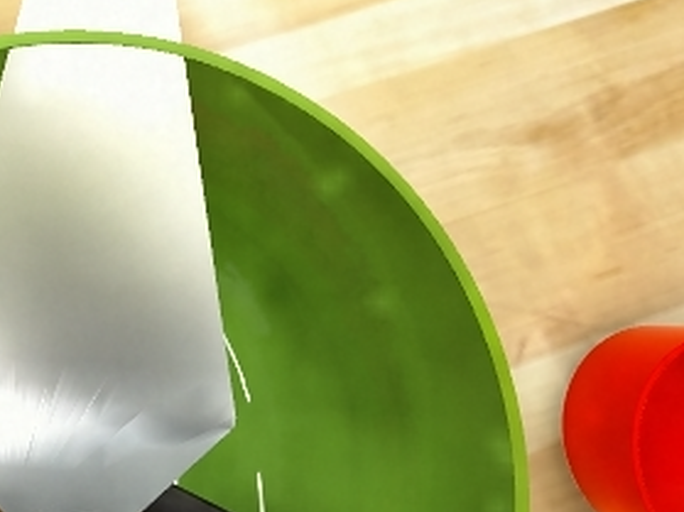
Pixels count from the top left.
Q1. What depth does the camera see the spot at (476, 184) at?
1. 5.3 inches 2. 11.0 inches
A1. 2

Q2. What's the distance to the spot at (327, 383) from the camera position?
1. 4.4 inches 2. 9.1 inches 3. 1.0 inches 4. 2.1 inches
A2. 2

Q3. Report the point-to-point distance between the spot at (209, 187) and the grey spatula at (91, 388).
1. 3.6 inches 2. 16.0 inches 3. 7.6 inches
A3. 1

